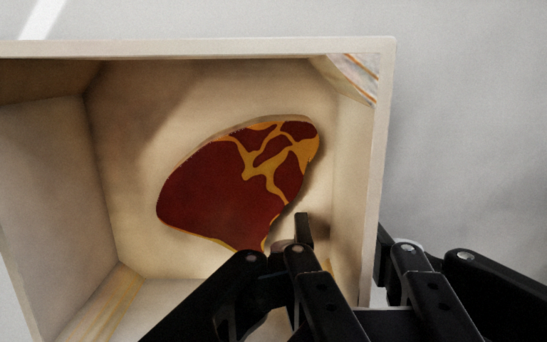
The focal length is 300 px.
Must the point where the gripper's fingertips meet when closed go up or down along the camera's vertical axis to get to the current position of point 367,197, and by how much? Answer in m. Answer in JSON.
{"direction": "up", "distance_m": 0.023}

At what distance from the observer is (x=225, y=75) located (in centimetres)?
14.2

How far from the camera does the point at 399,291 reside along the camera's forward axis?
12.0 centimetres

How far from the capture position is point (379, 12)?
137mm

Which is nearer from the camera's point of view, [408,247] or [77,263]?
[408,247]

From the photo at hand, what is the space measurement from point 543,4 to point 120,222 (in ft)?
0.766

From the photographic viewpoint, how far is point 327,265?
0.557 ft

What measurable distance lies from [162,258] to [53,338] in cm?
6.0

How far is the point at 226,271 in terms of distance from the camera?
10.5 centimetres

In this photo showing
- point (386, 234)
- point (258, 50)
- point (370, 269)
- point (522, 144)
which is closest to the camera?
point (258, 50)

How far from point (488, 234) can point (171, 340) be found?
180mm

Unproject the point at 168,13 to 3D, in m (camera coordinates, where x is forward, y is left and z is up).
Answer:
(0.137, 0.048, 0.072)

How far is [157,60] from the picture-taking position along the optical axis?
0.140m

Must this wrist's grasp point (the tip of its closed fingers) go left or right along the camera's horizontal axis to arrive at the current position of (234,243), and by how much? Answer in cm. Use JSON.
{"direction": "left", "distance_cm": 5.2}

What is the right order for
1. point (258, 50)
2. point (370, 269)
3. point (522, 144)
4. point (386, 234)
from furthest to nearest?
1. point (522, 144)
2. point (386, 234)
3. point (370, 269)
4. point (258, 50)

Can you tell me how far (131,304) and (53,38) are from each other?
0.138 meters

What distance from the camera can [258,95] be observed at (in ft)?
0.474

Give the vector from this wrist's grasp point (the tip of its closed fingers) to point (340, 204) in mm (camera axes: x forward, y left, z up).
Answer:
(-26, 1, 16)

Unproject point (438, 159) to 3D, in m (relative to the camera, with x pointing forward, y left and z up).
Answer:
(0.160, -0.087, 0.006)

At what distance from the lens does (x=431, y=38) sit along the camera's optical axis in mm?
140

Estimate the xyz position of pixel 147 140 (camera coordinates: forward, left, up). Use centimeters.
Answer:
(15.2, 6.4, 1.5)

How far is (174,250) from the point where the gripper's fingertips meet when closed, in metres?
0.091

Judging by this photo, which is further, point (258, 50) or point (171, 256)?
point (171, 256)

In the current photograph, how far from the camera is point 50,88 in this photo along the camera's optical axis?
0.119m

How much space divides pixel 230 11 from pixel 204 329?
12.8 centimetres

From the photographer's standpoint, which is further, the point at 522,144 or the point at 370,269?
the point at 522,144
